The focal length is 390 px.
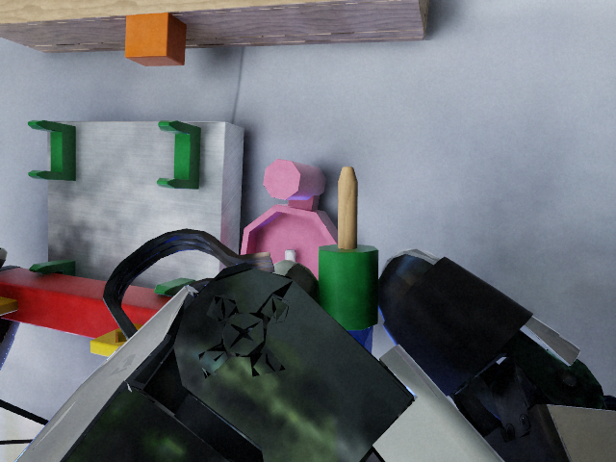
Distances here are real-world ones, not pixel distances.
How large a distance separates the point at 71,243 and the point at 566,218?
10.94 inches

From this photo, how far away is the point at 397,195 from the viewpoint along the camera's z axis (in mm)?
205

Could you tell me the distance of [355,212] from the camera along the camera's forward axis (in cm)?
11.9

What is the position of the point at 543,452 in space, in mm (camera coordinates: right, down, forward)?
(47, 44, 78)

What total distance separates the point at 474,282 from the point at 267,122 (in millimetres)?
158

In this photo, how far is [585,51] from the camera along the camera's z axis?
0.173m

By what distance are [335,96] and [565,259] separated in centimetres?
13.7

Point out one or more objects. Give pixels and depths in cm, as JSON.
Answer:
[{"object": "green cylinder", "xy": [357, 299], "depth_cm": 11.5}]

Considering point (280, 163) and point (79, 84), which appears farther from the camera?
point (79, 84)

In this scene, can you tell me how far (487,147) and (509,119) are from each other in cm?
1.5

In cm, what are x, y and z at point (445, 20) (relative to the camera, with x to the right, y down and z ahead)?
(6.6, -10.2, 19.1)

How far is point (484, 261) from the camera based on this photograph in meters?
0.193

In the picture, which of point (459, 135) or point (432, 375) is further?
point (459, 135)

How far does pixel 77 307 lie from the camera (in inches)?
7.86

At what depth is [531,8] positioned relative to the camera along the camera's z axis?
0.586 feet

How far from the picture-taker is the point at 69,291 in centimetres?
20.7

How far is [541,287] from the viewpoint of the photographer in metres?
0.186

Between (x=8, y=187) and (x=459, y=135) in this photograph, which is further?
(x=8, y=187)
